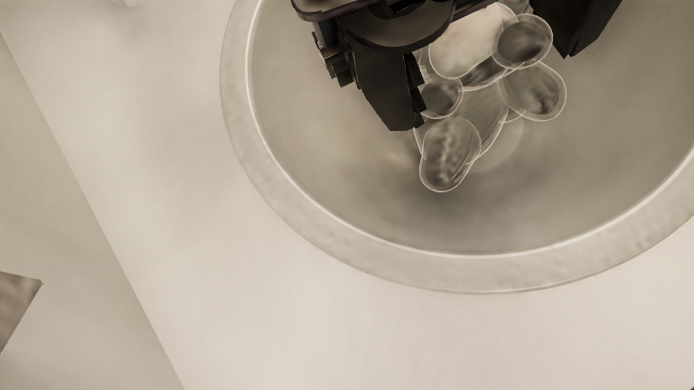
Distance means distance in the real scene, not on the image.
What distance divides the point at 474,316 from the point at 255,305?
5.9cm

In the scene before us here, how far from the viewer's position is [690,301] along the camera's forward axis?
121 millimetres

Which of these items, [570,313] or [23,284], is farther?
[570,313]

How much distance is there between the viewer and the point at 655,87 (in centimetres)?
16.6

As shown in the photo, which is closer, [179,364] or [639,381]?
[639,381]

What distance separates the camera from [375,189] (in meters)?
0.19

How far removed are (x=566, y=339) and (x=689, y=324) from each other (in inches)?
1.13

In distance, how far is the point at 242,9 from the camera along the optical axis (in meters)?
0.17

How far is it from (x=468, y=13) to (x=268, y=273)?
9.1 centimetres

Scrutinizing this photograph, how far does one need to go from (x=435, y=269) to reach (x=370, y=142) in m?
0.09

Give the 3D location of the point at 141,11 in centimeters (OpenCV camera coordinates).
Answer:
(-7.6, -6.8, 18.3)

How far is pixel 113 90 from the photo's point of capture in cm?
17.3

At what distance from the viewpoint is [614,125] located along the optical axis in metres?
0.18

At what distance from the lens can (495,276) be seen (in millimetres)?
129

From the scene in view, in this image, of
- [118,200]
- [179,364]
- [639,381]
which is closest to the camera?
[639,381]

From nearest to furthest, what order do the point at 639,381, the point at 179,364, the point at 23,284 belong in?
the point at 23,284, the point at 639,381, the point at 179,364

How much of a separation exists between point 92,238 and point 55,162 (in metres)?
0.03

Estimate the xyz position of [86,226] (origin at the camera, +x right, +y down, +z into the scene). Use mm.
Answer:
(-77, 9, 147)

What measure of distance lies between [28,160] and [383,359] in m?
0.11

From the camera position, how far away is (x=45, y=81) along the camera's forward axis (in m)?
0.18

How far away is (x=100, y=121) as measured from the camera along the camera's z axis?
170 mm

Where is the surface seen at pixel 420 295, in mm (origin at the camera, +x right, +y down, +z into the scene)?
(20, 27, 132)

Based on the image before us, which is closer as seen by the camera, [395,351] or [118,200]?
[395,351]
